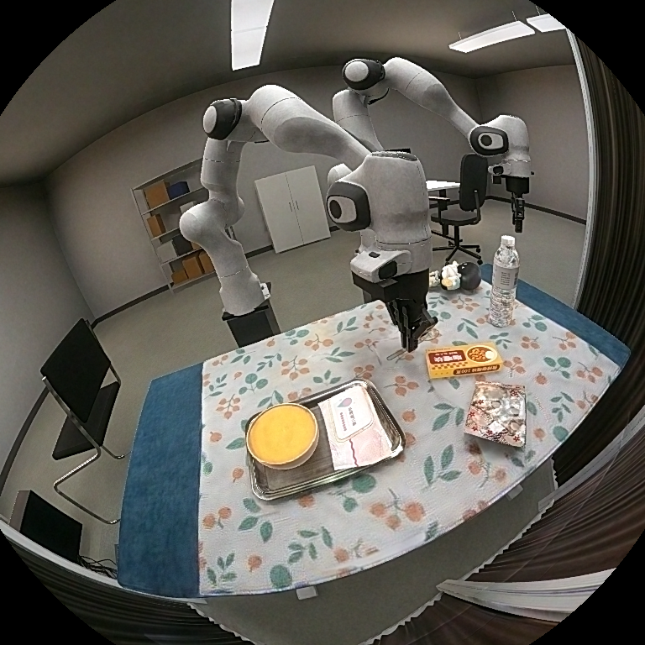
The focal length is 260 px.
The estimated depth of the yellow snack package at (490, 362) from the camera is 430 millimeters.
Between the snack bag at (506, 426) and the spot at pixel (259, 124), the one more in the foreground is the snack bag at (506, 426).
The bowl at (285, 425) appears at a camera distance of 403 millimeters.
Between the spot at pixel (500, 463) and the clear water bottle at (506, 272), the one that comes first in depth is the spot at pixel (500, 463).
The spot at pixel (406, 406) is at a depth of 434 millimeters.
